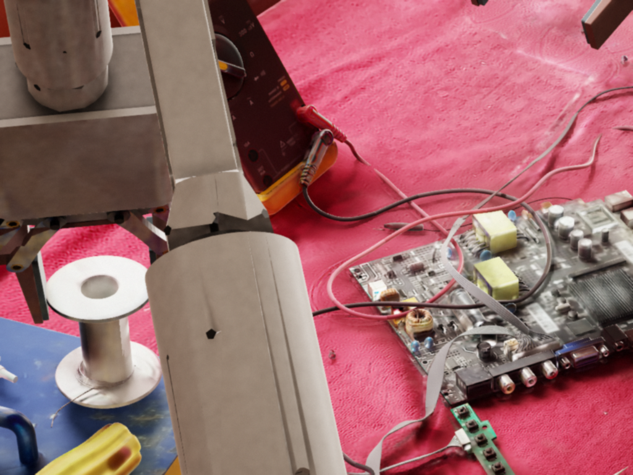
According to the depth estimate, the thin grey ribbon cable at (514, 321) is 1.39 m from the camera.
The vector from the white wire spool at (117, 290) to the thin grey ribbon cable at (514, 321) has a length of 0.33 m.
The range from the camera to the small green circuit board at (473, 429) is 1.33 m.
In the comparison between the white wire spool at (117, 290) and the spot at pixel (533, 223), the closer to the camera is the white wire spool at (117, 290).
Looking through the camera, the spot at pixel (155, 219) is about 1.08 m away.
